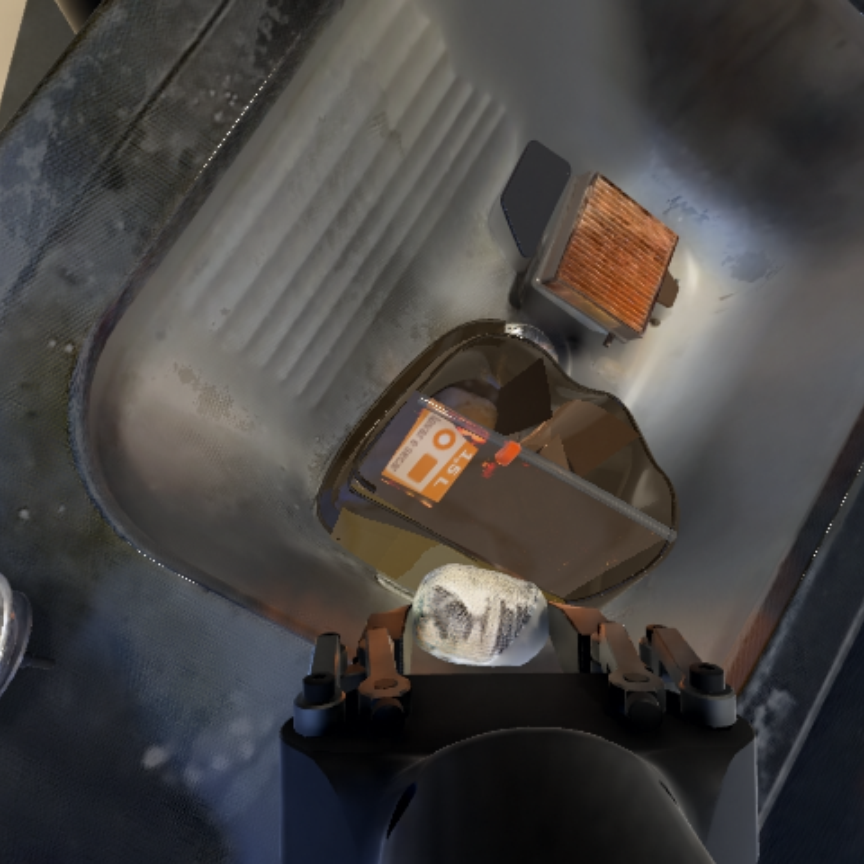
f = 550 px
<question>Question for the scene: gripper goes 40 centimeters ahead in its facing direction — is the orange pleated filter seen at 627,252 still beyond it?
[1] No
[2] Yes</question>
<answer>1</answer>
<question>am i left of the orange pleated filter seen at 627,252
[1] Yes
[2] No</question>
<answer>1</answer>
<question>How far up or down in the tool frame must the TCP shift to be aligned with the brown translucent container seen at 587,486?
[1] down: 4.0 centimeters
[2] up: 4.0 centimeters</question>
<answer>2</answer>
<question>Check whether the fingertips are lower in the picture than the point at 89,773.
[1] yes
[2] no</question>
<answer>2</answer>
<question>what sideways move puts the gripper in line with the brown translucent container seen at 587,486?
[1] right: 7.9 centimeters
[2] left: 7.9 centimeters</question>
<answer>1</answer>
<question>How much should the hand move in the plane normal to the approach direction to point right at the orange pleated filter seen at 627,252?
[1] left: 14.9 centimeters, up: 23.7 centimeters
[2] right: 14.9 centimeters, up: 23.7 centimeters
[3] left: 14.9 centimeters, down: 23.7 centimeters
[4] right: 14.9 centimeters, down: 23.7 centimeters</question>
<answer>2</answer>
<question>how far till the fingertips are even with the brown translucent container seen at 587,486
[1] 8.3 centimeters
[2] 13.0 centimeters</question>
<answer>2</answer>
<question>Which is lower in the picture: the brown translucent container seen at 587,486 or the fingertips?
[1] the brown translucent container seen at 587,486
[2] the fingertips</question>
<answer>2</answer>
